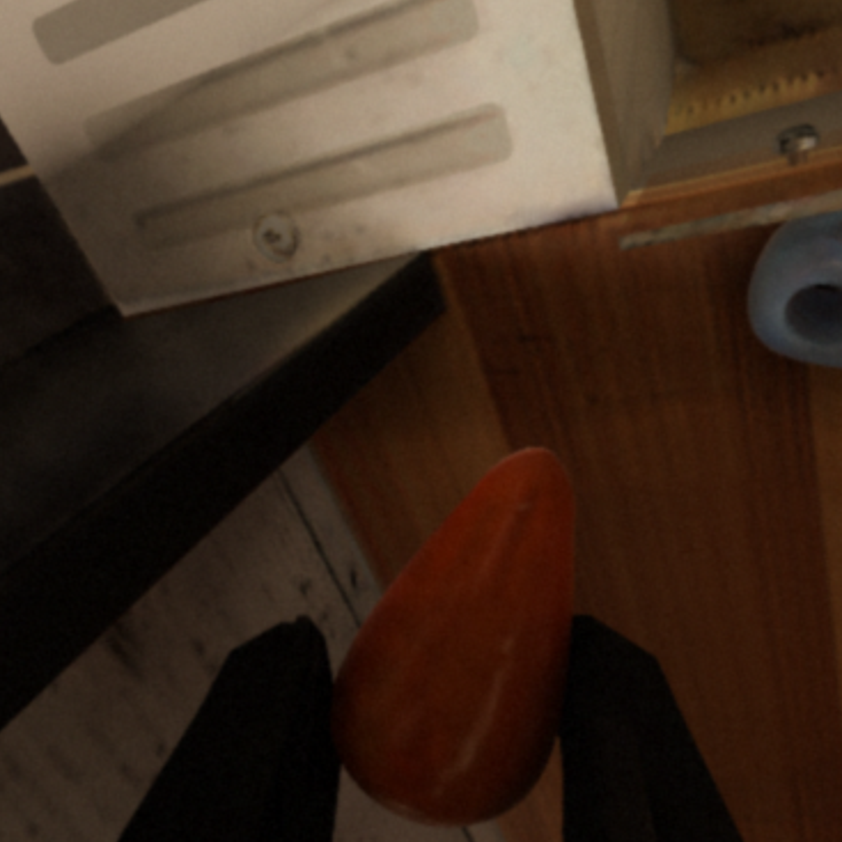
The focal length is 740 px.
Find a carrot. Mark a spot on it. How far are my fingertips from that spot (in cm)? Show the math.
Where the fingertips would meet: at (449, 683), depth ≈ 10.8 cm
Carrot: at (446, 687), depth ≈ 9.0 cm
Ahead = object depth - fingertip depth = 9.0 - 10.8 = -1.8 cm
Right of the fingertips ≈ 0.1 cm
Down from the fingertips ≈ -0.5 cm
Total distance = sqrt(ahead^2 + right^2 + down^2) = sqrt((-1.8)^2 + 0.1^2 + (-0.5)^2) = 1.9 cm
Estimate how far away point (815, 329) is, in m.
0.110
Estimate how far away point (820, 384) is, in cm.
13.0
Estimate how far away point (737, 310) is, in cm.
12.7
